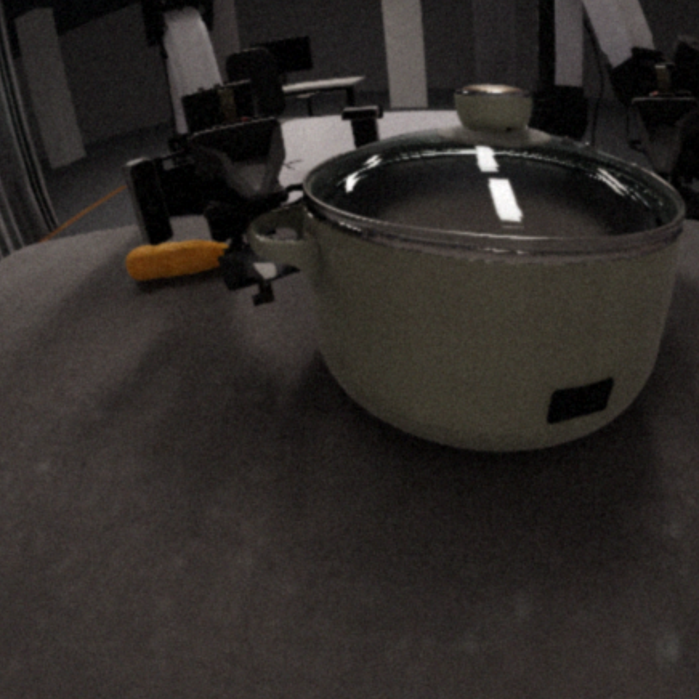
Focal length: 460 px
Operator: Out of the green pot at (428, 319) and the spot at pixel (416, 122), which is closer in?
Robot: green pot at (428, 319)
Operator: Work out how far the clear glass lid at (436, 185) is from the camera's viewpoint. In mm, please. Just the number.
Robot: 201
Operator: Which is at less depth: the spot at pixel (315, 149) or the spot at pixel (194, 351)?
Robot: spot at pixel (194, 351)
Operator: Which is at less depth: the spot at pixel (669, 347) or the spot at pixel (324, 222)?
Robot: spot at pixel (324, 222)
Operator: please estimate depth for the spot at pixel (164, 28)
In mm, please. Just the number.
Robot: 404
